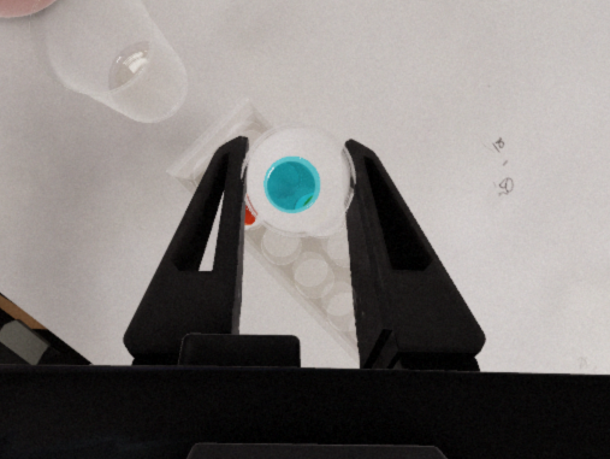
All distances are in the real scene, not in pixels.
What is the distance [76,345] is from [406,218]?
0.38 m

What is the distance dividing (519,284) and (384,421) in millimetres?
385

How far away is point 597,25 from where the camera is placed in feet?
1.19

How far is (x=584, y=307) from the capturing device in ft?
1.26

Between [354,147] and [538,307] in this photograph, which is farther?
[538,307]

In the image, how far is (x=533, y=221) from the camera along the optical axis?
14.70 inches

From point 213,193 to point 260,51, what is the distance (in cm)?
28.4

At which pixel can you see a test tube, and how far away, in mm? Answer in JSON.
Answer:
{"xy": [306, 200], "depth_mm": 172}

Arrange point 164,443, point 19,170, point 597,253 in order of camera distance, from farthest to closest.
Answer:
point 597,253, point 19,170, point 164,443

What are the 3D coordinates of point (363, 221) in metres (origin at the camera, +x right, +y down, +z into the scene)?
(0.014, -0.002, 0.090)

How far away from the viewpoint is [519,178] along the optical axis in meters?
0.37

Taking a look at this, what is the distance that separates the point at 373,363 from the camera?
0.266ft

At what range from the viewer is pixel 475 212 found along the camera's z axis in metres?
0.37

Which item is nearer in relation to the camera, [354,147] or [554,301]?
[354,147]

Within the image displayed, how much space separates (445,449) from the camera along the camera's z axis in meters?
0.05

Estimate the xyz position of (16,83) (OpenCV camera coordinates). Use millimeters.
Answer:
(-265, -133, 328)

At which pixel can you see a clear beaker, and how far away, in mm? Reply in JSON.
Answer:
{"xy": [108, 24], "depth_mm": 287}

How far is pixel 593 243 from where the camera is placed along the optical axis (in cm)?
38.0

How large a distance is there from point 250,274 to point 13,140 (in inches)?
9.94
